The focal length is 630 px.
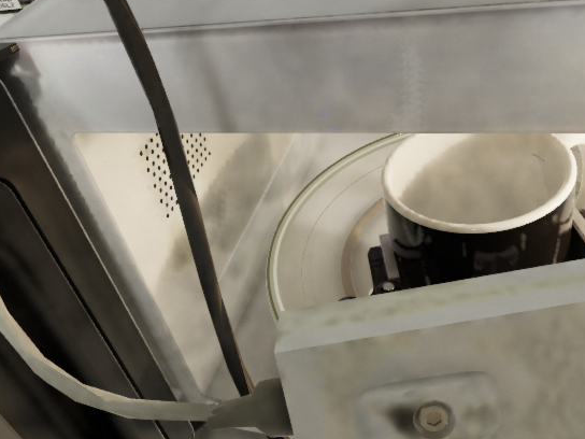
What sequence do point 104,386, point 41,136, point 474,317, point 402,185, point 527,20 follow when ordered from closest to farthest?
point 474,317 < point 527,20 < point 41,136 < point 104,386 < point 402,185

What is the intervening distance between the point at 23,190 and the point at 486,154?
21.0cm

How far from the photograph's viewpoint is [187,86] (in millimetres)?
205

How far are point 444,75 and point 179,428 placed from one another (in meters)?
0.242

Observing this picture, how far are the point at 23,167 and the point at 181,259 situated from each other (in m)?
0.110

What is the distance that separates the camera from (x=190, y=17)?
0.195m

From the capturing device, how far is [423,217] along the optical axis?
25.2cm

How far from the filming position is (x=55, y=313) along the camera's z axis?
0.236m

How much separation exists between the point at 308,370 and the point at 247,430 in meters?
0.264

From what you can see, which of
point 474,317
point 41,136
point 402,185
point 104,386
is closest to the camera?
point 474,317

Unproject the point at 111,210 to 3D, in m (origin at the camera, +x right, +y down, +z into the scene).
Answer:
(-0.076, -0.004, 0.263)

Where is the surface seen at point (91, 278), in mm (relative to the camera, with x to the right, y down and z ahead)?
(-84, 24, 261)

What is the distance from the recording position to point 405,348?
4.80 inches

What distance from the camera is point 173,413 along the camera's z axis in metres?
0.138

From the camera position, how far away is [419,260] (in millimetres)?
268

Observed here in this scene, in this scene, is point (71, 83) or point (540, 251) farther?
point (540, 251)

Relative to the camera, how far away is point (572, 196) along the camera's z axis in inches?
9.98

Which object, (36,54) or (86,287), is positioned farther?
(86,287)

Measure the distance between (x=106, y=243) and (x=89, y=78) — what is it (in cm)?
8.6

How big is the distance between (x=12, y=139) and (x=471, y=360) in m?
0.172

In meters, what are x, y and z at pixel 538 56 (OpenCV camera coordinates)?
(0.064, -0.042, 0.164)

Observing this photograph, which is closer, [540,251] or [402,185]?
[540,251]

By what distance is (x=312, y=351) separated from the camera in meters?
0.123
